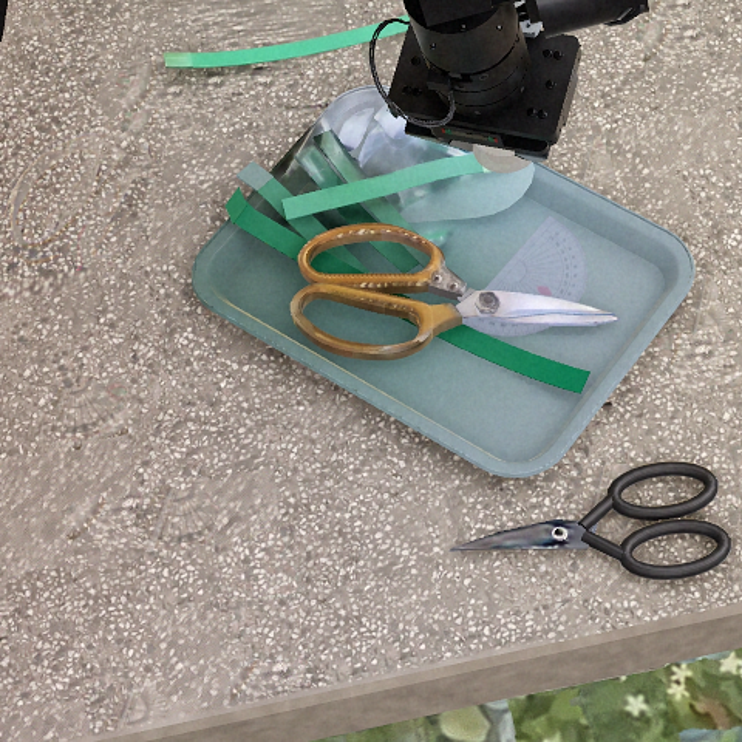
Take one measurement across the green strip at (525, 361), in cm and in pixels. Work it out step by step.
True span ≈ 10.1 cm
Edge pixels: (443, 331), (585, 384)
Span in pixels = √((585 − 443)² + (384 − 331)²) = 152 px
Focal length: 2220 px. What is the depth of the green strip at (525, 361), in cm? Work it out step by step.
Depth = focal length × true span / span in pixels = 2220 × 10.1 / 152 = 147.5 cm
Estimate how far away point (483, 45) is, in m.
1.19
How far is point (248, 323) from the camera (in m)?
1.40
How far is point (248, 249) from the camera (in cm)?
145.3
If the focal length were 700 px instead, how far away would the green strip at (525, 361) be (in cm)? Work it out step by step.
Depth = focal length × true span / span in pixels = 700 × 10.1 / 152 = 46.5 cm
